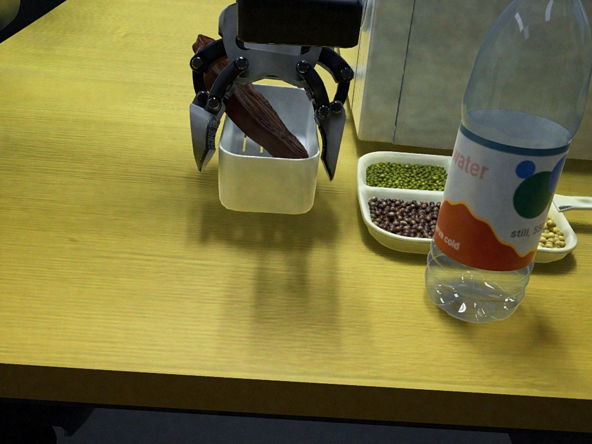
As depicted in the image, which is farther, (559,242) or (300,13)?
(559,242)

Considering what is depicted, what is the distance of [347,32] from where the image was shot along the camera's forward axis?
364 millimetres

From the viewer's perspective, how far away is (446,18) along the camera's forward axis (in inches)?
22.85

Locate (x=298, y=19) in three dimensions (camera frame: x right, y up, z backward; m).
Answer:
(0.001, 0.109, -0.359)

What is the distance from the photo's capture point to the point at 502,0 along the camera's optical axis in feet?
1.879

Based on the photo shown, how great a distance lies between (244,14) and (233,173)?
12.8cm

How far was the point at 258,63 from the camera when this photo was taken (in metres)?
0.457

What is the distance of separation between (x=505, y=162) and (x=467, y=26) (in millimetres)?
260

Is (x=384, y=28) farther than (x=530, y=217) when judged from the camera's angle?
Yes

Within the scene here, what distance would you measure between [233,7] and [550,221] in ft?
0.934

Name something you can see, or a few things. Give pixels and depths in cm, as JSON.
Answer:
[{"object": "white divided plate", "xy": [393, 243], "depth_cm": 48.2}, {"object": "clear water bottle", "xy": [466, 259], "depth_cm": 40.0}]

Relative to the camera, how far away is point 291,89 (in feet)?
1.919

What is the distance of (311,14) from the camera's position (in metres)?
0.357

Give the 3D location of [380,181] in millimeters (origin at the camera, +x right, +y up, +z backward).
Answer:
(73, 35, -576)

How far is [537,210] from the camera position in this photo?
38.2 centimetres

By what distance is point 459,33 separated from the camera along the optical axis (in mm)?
587

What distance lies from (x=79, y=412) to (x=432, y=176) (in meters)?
0.823

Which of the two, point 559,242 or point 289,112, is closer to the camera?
point 559,242
